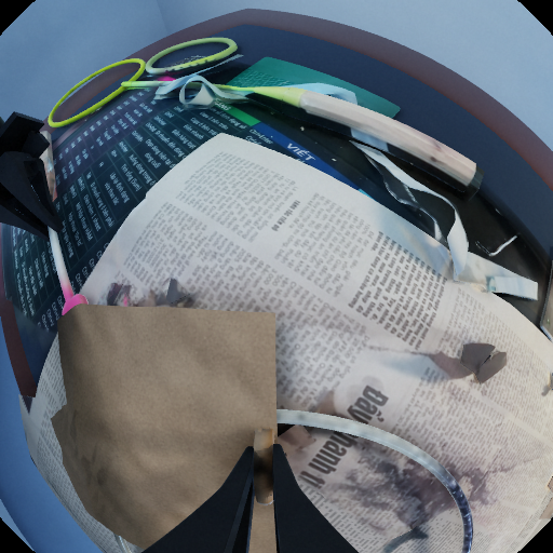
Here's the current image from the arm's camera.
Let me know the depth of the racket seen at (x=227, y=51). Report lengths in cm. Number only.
26.0
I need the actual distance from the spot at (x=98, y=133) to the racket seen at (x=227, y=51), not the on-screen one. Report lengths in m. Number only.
0.214
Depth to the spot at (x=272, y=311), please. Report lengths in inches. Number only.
5.0
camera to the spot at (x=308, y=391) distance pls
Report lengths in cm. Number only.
11.5
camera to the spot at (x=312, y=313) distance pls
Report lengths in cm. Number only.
12.7
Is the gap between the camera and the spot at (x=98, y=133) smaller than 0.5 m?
Yes
